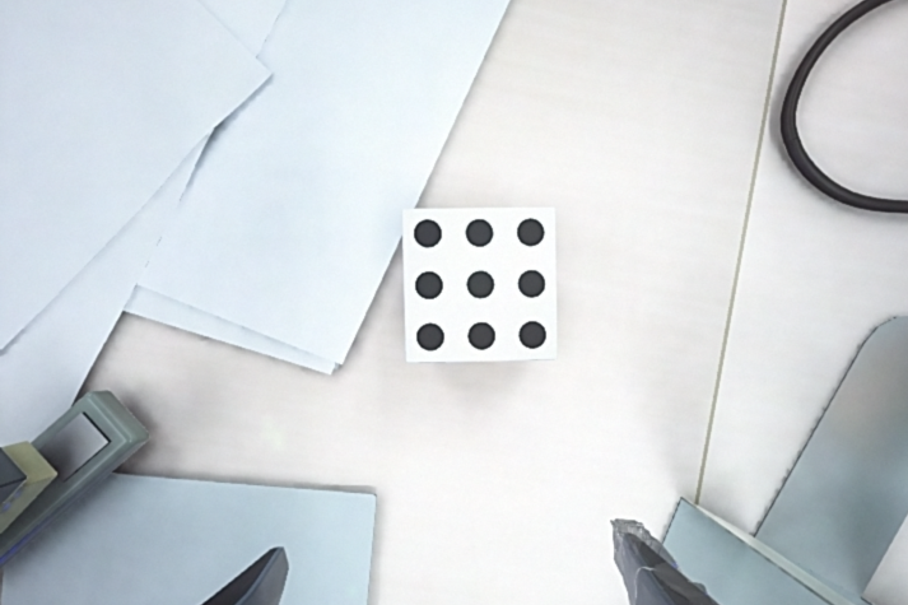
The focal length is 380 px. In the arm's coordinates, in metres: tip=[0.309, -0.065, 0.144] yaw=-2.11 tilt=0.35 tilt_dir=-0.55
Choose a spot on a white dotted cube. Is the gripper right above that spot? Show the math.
White dotted cube: at (506, 282)
Going straight down, the gripper lands at: (465, 450)
Gap right in the picture ≈ 0.019 m
Gap up in the picture ≈ 0.077 m
Picture right, in the arm's axes = (cos(yaw), sin(yaw)) = (cos(-2.11), sin(-2.11)) = (-0.513, -0.858)
Picture up, in the arm's axes = (-sin(yaw), cos(yaw)) = (0.858, -0.513)
Move = gap right · picture right + gap up · picture up = 0.019 · (-0.513, -0.858) + 0.077 · (0.858, -0.513) = (0.056, -0.056) m
Goal = tip + move = (0.309, -0.065) + (0.056, -0.056) = (0.365, -0.121) m
Distance to move = √(0.056² + (-0.056)²) = 0.079 m
Lined up (within 0.02 m)? 0.079 ≥ 0.02, so no
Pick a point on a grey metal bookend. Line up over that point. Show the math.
Grey metal bookend: at (897, 362)
Going straight down, the gripper lands at: (465, 450)
Gap right in the picture ≈ 0.233 m
Gap up in the picture ≈ 0.037 m
Picture right, in the arm's axes = (cos(yaw), sin(yaw)) = (cos(-2.11), sin(-2.11)) = (-0.513, -0.858)
Picture up, in the arm's axes = (-sin(yaw), cos(yaw)) = (0.858, -0.513)
Move = gap right · picture right + gap up · picture up = 0.233 · (-0.513, -0.858) + 0.037 · (0.858, -0.513) = (-0.088, -0.219) m
Goal = tip + move = (0.309, -0.065) + (-0.088, -0.219) = (0.221, -0.284) m
Distance to move = √((-0.088)² + (-0.219)²) = 0.236 m
Already lined up (within 0.02 m)? 0.236 ≥ 0.02, so no
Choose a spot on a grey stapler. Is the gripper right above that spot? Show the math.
Grey stapler: at (98, 448)
Going straight down, the gripper lands at: (465, 450)
Gap right in the picture ≈ -0.166 m
Gap up in the picture ≈ 0.014 m
Picture right, in the arm's axes = (cos(yaw), sin(yaw)) = (cos(-2.11), sin(-2.11)) = (-0.513, -0.858)
Picture up, in the arm's axes = (-sin(yaw), cos(yaw)) = (0.858, -0.513)
Move = gap right · picture right + gap up · picture up = -0.166 · (-0.513, -0.858) + 0.014 · (0.858, -0.513) = (0.097, 0.135) m
Goal = tip + move = (0.309, -0.065) + (0.097, 0.135) = (0.406, 0.070) m
Distance to move = √(0.097² + 0.135²) = 0.166 m
Lined up (within 0.02 m)? 0.166 ≥ 0.02, so no
